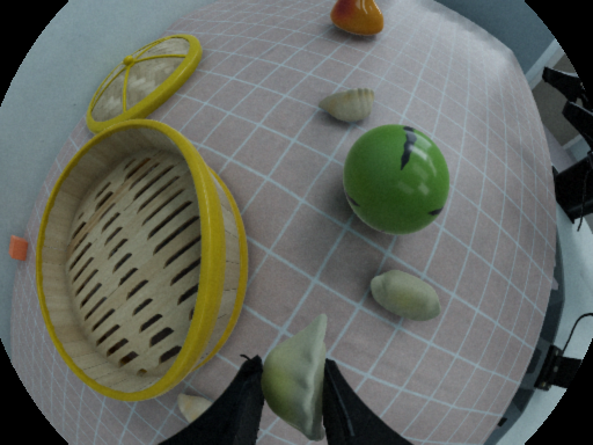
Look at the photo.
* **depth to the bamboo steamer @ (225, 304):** 122 mm
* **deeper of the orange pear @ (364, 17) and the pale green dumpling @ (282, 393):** the orange pear
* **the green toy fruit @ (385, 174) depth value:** 108 mm
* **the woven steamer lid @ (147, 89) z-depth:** 195 mm
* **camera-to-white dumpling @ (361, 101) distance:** 172 mm
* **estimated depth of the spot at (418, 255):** 162 mm
